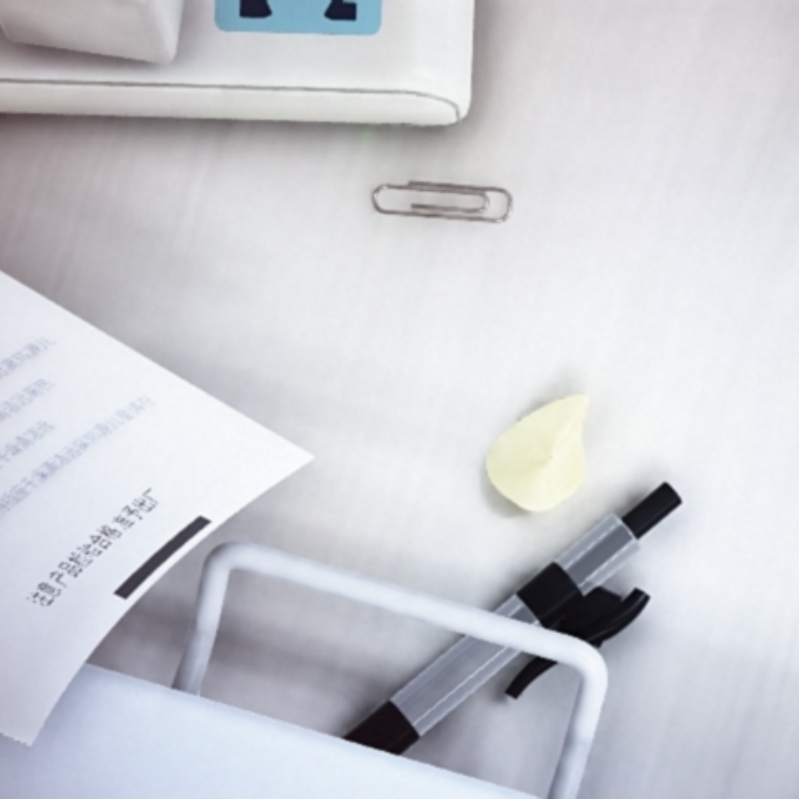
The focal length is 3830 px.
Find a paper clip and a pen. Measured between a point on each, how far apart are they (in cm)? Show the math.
Paper clip: pixel (470, 187), depth ≈ 82.9 cm
Pen: pixel (560, 600), depth ≈ 80.2 cm
Gap across the image ≈ 9.0 cm
Depth gap = 82.9 - 80.2 = 2.7 cm
Straight-line distance = √(gap across the image² + depth gap²) = √(9.0² + 2.7²) = 9.4 cm
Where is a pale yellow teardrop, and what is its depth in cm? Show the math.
Location: (538, 478)
Edge pixels: (524, 416), (574, 491)
Apparent size = √((574 - 524)² + (491 - 416)²) = 90 px
Actual size ≈ 1.9 cm
Depth = focal length · actual size / apparent size = 3830 · 1.9 / 90 = 80.9 cm
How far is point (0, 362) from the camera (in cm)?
76.6
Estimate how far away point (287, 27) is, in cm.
80.7
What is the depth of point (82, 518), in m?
0.75
